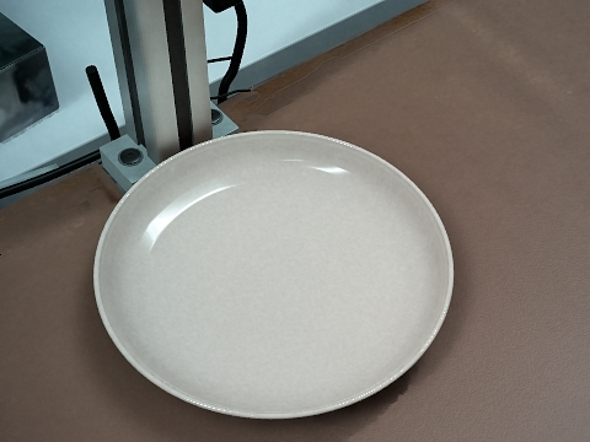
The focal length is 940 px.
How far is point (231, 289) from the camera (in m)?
0.541
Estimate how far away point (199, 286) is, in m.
0.539
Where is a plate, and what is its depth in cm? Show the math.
Position in the image: (261, 310)
Edge pixels: (93, 274), (453, 274)
Size in pixels = 453 − 93 = 360 px
Real size ≈ 19.9 cm
Depth = focal length × real size / size in pixels = 940 × 19.9 / 360 = 52.0 cm
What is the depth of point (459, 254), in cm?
57.7
